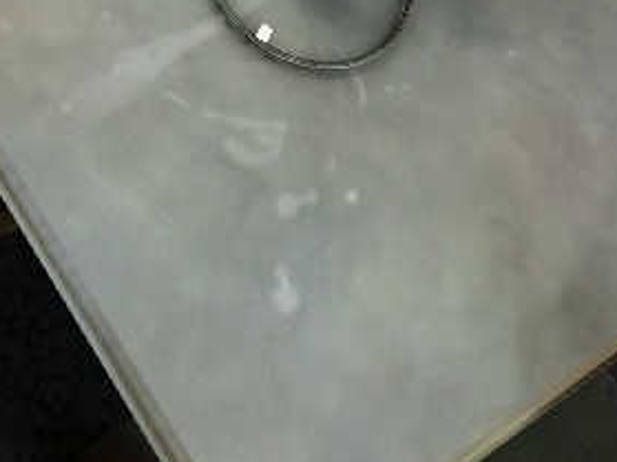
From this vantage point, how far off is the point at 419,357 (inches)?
31.8 inches
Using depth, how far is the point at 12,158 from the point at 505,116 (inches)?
15.4 inches
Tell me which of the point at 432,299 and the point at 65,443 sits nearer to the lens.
the point at 432,299
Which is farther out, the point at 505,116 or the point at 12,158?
the point at 505,116
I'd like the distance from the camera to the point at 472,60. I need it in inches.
35.6 inches
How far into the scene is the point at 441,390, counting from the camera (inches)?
31.7 inches
